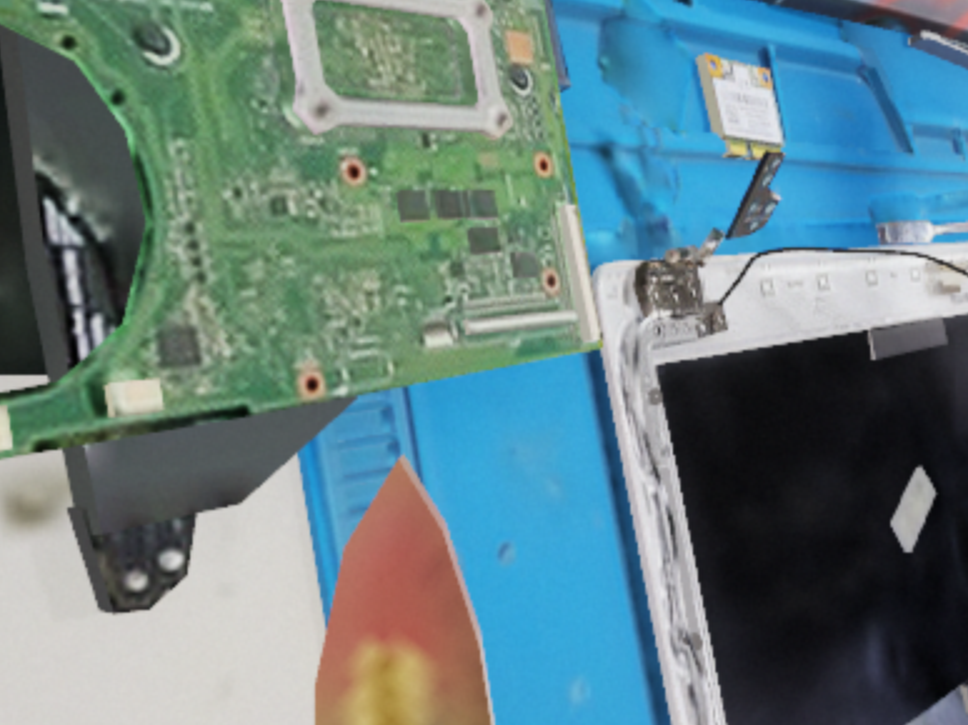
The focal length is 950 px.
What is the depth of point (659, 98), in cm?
26.1
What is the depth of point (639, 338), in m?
0.23
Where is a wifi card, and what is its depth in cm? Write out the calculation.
Position in the image: (754, 111)
Edges: (731, 60), (753, 159)
Span in the image = sqrt((753 - 731)**2 + (159 - 60)**2) = 101 px
Actual span ~ 3.0 cm
Depth = focal length * actual span / span in the image = 950 * 3.0 / 101 = 28.2 cm
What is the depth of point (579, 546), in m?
0.22
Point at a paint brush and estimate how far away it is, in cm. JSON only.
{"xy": [393, 706], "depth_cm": 9.6}
